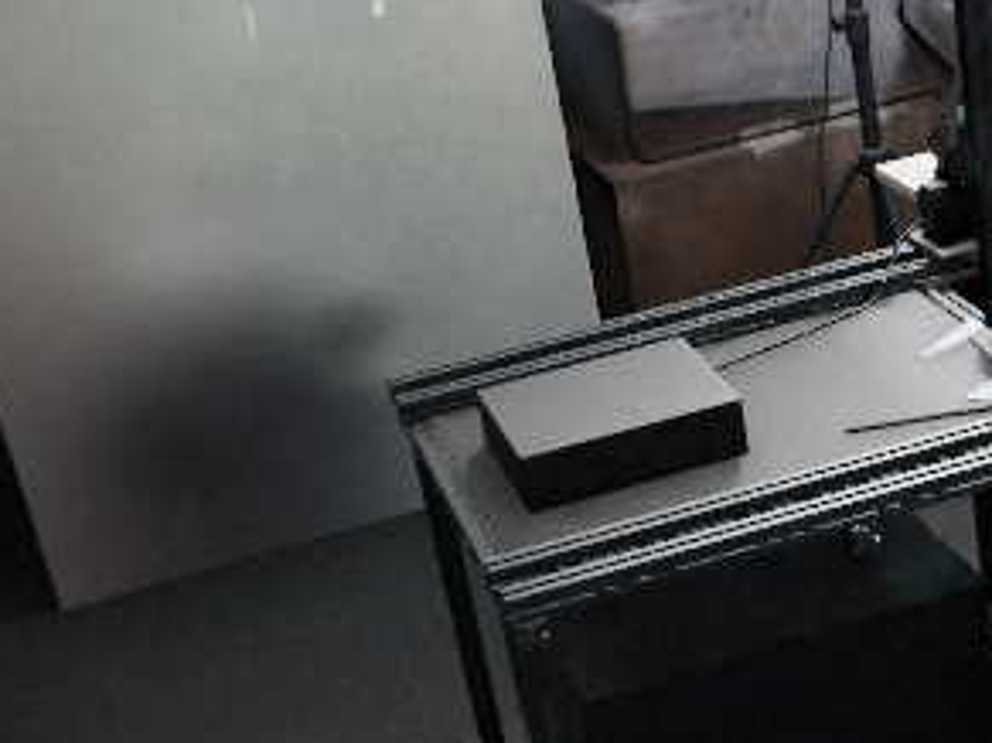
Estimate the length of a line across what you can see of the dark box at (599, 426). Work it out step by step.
Physical size: about 28.1 cm
Opposite edges: (494, 455), (732, 391)
Size in the image = sqrt((732 - 494)^2 + (455 - 391)^2) = 246 px
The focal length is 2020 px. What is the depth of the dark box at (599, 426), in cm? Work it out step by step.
Distance from the camera = focal length * physical size / size in the image = 2020 * 28.1 / 246 = 230.7 cm
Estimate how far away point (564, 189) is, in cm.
386.2
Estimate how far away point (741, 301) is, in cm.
268.7
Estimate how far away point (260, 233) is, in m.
3.704
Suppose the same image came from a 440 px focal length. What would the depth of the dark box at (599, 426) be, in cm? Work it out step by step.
Distance from the camera = focal length * physical size / size in the image = 440 * 28.1 / 246 = 50.3 cm
